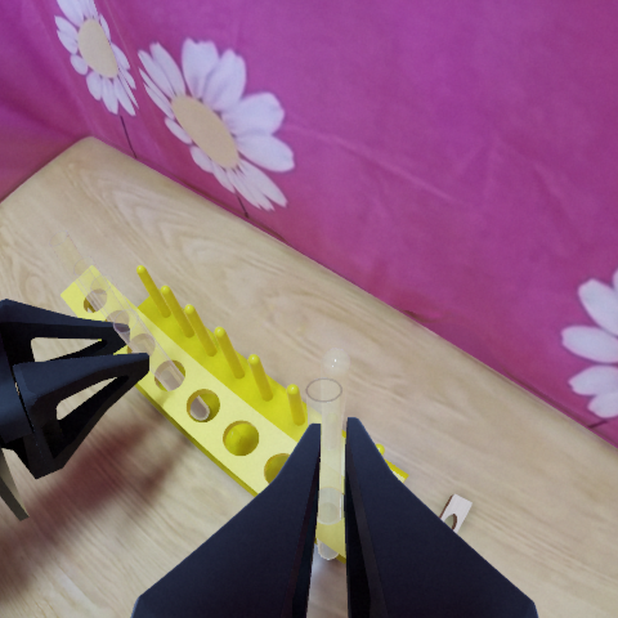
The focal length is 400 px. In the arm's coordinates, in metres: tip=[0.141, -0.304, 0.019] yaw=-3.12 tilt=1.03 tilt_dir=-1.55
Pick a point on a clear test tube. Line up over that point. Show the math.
Clear test tube: at (113, 300)
Where the gripper would land: (330, 476)
Gap right in the image ≈ -0.128 m
Gap up in the image ≈ 0.083 m
Image right, in the arm's axes = (cos(yaw), sin(yaw)) = (cos(-3.12), sin(-3.12)) = (-1.000, -0.022)
Image up, in the arm's axes = (-sin(yaw), cos(yaw)) = (0.022, -1.000)
Move = gap right × image right + gap up × image up = -0.128 × (-1.000, -0.022) + 0.083 × (0.022, -1.000) = (0.130, -0.080) m
Goal = tip + move = (0.141, -0.304) + (0.130, -0.080) = (0.271, -0.384) m
Distance to move = √(0.130² + (-0.080)²) = 0.153 m
Already lined up (within 0.02 m)? 0.153 ≥ 0.02, so no
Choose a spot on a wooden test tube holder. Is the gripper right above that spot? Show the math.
Wooden test tube holder: at (457, 505)
Where the gripper would land: (330, 476)
Gap right in the image ≈ 0.099 m
Gap up in the image ≈ -0.008 m
Image right, in the arm's axes = (cos(yaw), sin(yaw)) = (cos(-3.12), sin(-3.12)) = (-1.000, -0.022)
Image up, in the arm's axes = (-sin(yaw), cos(yaw)) = (0.022, -1.000)
Move = gap right × image right + gap up × image up = 0.099 × (-1.000, -0.022) + (-0.008) × (0.022, -1.000) = (-0.099, 0.006) m
Goal = tip + move = (0.141, -0.304) + (-0.099, 0.006) = (0.042, -0.298) m
Distance to move = √((-0.099)² + 0.006²) = 0.099 m
Lined up (within 0.02 m)? 0.099 ≥ 0.02, so no
